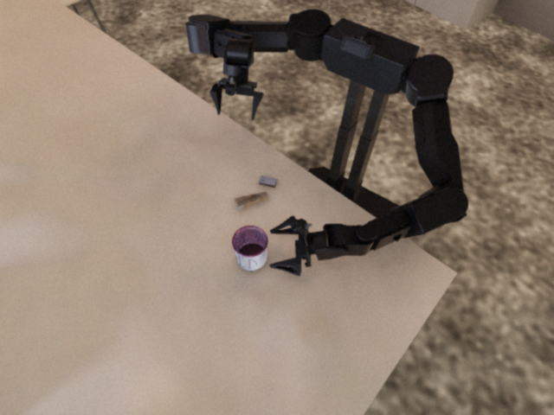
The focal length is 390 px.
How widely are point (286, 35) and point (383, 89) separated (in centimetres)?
35.1

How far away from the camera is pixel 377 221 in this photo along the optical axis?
3.173 ft

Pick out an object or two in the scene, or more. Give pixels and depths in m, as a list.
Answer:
- purple mesh bin [253, 245]: 1.069 m

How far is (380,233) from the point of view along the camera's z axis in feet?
3.112

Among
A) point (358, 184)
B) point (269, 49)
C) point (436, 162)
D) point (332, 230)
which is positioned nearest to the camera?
point (332, 230)

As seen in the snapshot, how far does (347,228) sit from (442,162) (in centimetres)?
32.6

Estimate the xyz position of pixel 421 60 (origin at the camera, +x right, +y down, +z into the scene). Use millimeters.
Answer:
(406, -411, 1078)

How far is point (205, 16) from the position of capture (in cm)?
123.7

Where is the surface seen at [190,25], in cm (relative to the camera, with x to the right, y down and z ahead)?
(-27.5, -58.1, 122.9)

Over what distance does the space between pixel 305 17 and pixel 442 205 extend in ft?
2.334

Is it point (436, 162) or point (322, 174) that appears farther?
point (322, 174)

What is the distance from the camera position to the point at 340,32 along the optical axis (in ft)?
3.788

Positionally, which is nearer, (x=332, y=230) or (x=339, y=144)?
(x=332, y=230)

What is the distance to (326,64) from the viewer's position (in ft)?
3.996

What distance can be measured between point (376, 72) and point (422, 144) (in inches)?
10.30

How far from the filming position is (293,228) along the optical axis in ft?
3.030

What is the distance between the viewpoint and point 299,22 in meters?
1.194

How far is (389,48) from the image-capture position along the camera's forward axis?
111.2 cm
